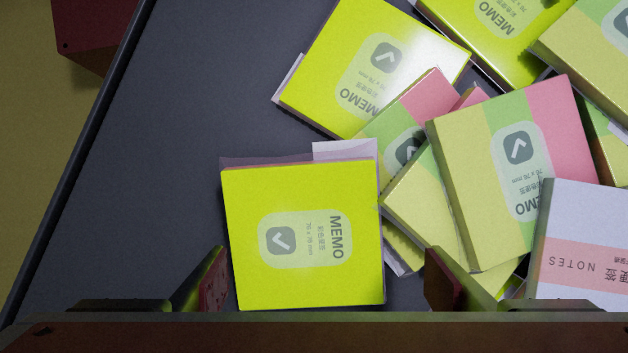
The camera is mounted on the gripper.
Let me check the distance from the point at (431, 69) to the pink green yellow note packet near (484, 193). Roughly is fine. Tell me briefly. -> Looks like 7 cm.
Tell me the distance between the camera and the pink green yellow note packet near (484, 193). Roughly is fine. Tell me briefly. -> Maybe 23 cm.
Depth-wise, the point at (262, 177) or the point at (275, 53): which comes first? Tell me briefly. -> Should be the point at (262, 177).
Range to the point at (117, 245)? Roughly is fine. Answer in a sentence. -> I'd estimate 27 cm.
Are the camera and the point at (431, 69) more than 36 cm apart? Yes or no? -> no
Would you say the point at (96, 257) sits under 10 cm away from the camera? Yes or no? -> no
Camera distance of the point at (145, 185)? Roughly is fine. Answer in a sentence. -> It's about 27 cm away.
